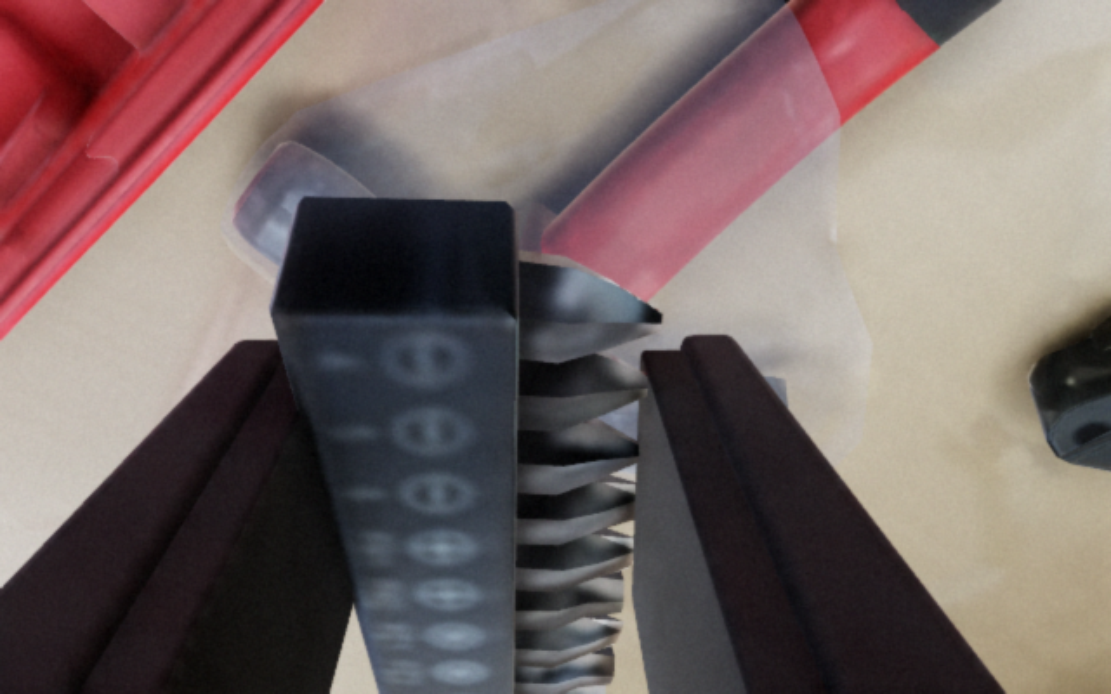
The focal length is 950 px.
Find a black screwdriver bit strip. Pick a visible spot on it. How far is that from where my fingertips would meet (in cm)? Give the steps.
Where the fingertips would meet: at (489, 480), depth ≈ 7.4 cm
Black screwdriver bit strip: at (493, 471), depth ≈ 6.5 cm
Forward = object depth - fingertip depth = 6.5 - 7.4 = -0.9 cm
Right of the fingertips ≈ 0.1 cm
Down from the fingertips ≈ -0.2 cm
Straight-line distance = √(forward² + right² + down²) = √((-0.9)² + 0.1² + (-0.2)²) = 0.9 cm
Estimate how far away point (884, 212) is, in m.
0.162
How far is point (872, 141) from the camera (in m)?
0.153
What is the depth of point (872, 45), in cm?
12.7
